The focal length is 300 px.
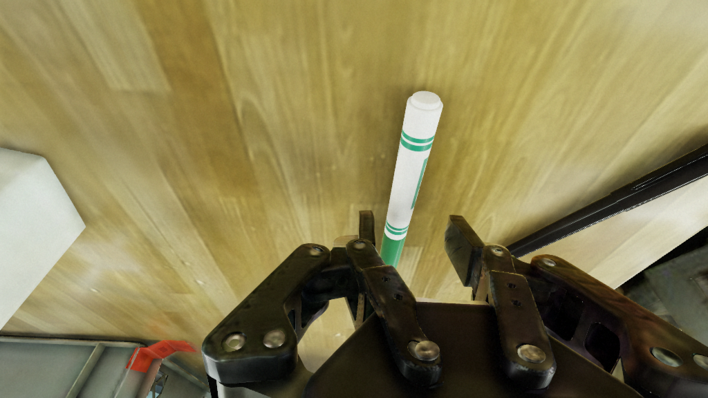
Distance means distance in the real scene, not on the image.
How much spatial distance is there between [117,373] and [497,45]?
1.671 feet

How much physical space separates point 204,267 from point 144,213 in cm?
7.0

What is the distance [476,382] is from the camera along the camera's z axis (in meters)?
0.072

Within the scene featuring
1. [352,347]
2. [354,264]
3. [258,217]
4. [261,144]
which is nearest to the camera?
[352,347]

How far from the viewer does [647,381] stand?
77 mm

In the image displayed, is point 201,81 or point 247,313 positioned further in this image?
point 201,81

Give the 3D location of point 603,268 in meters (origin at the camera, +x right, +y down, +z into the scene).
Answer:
(0.192, 0.053, 0.228)

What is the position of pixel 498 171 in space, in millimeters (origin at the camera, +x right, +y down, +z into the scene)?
(78, -15, 161)

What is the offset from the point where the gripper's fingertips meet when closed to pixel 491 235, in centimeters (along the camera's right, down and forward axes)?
(6.4, 0.9, 3.1)

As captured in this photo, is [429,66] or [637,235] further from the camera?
[637,235]

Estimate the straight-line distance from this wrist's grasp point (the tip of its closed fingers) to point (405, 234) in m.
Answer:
0.015

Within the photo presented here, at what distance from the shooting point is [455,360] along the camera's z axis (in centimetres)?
7.7

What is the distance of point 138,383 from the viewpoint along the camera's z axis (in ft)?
1.286

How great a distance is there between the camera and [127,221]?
8.04 inches

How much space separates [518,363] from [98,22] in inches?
6.99

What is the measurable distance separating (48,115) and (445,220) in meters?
0.220

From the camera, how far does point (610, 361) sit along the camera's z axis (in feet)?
0.325

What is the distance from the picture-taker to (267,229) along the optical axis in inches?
8.11

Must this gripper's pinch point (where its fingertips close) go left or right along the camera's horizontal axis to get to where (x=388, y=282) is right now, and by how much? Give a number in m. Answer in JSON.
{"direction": "left", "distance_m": 0.019}

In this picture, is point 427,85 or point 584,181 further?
point 584,181

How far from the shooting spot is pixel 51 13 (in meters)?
0.111

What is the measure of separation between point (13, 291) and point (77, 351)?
314 millimetres

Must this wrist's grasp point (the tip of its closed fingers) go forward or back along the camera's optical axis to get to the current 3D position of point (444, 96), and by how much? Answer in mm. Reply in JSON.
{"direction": "back", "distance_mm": 41}

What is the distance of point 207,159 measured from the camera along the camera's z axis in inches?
6.35

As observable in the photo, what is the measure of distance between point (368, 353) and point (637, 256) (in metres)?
0.244

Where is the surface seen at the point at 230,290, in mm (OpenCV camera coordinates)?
(-115, 85, 277)

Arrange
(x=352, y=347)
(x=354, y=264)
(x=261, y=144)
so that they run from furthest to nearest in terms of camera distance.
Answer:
(x=261, y=144) → (x=354, y=264) → (x=352, y=347)
